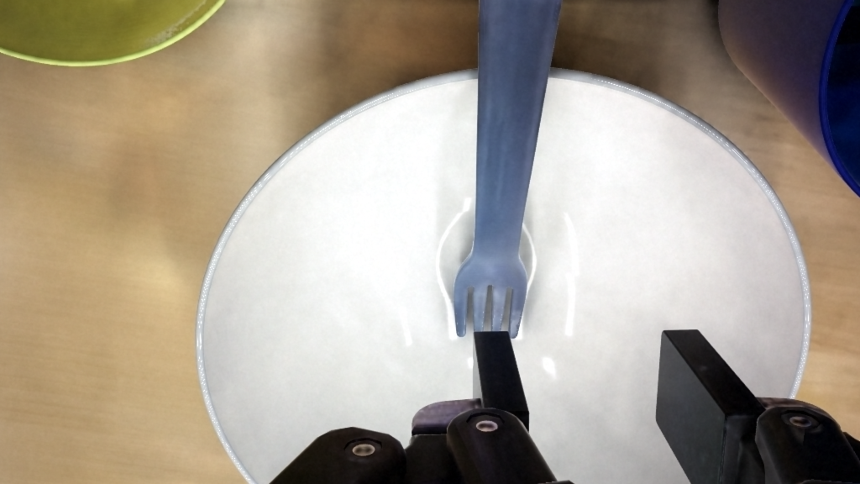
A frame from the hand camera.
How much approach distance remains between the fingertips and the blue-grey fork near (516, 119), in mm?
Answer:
Close to 49 mm.
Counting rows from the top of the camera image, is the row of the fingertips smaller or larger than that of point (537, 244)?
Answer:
The row number is larger for the fingertips.
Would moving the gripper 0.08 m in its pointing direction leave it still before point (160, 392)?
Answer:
yes
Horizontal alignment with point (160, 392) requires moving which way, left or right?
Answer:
left
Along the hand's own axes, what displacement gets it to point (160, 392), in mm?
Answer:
The TCP reaches point (160, 392) after a tool-frame translation of 139 mm to the left, 78 mm down and 146 mm forward.
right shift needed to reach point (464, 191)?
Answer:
no
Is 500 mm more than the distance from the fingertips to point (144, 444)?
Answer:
yes
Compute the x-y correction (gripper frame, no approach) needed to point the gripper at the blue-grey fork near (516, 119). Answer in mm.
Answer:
Shift 9 mm to the left and 46 mm up.
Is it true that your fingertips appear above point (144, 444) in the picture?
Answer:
Yes.
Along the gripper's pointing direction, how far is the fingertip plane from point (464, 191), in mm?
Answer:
118 mm ahead.
